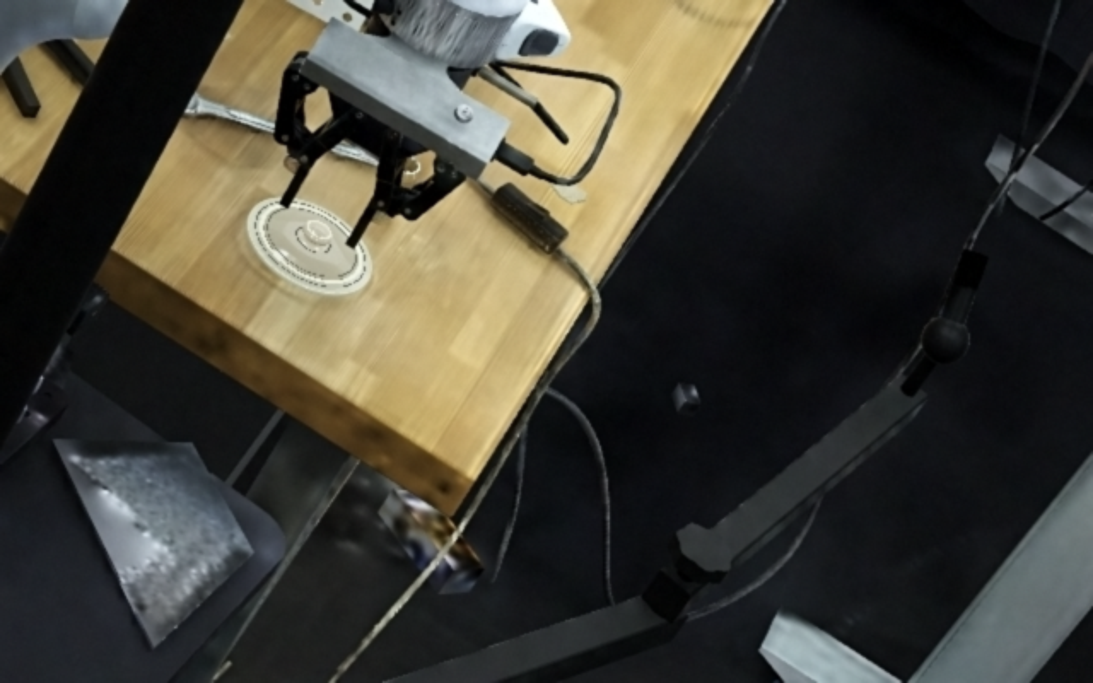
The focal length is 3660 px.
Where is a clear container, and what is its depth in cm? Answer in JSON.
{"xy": [294, 239], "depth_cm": 247.1}
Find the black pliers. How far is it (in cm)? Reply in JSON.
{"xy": [14, 77], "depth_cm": 246.0}
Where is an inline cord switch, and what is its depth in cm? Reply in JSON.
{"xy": [538, 231], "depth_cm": 261.4}
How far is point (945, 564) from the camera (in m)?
3.892
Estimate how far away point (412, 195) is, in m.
2.440
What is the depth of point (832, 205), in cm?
430.6
